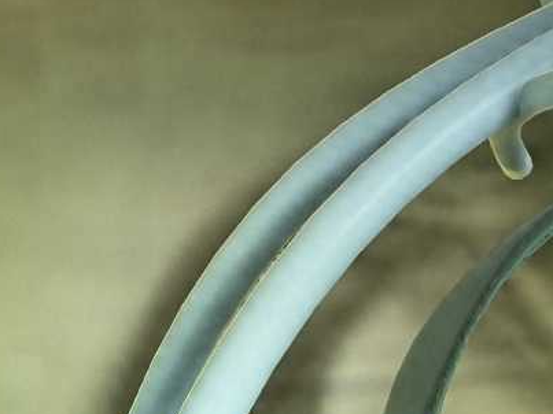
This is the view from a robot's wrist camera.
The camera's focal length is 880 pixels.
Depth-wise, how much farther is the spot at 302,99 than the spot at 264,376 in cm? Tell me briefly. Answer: Roughly 5.7 cm farther from the camera.
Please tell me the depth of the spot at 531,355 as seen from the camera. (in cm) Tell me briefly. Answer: Close to 13.9 cm.
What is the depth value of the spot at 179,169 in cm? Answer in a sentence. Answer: Its depth is about 13.0 cm.
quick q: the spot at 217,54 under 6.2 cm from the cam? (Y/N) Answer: N
